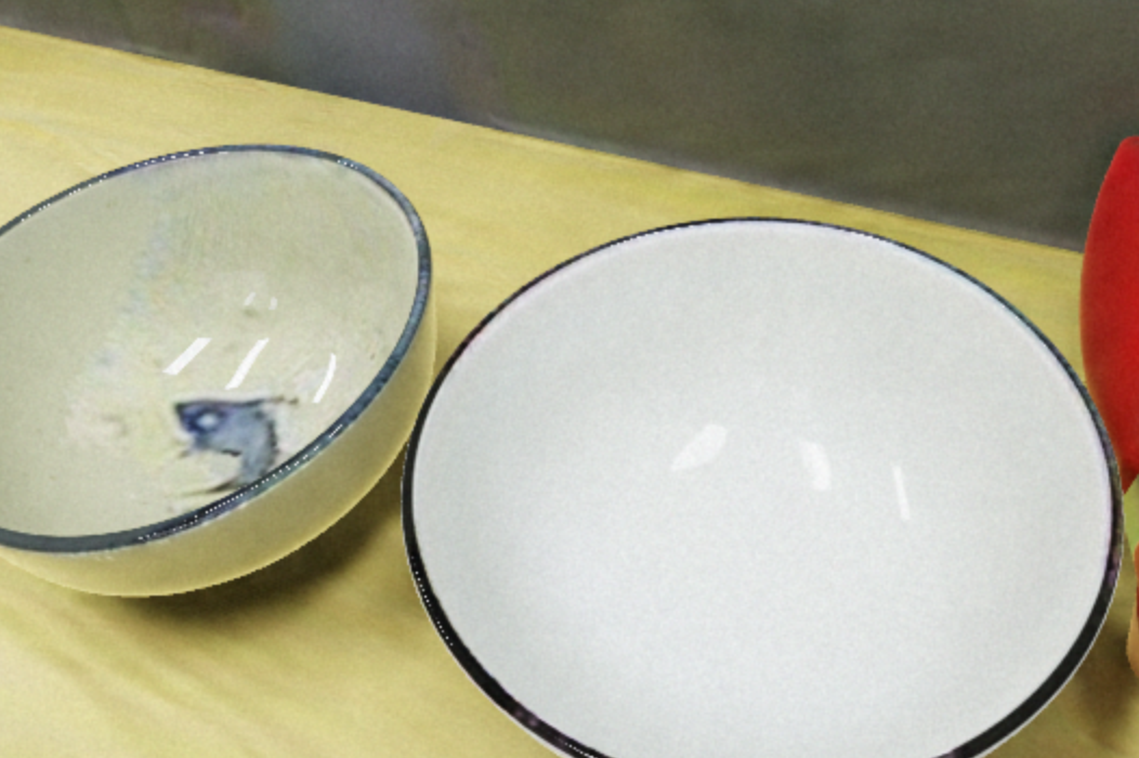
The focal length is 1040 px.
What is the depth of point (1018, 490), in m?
0.21
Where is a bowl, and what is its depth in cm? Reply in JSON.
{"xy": [94, 440], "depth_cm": 24.9}
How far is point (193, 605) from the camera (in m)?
0.24
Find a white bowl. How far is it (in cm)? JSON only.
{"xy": [856, 414], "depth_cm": 24.4}
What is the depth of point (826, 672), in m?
0.21
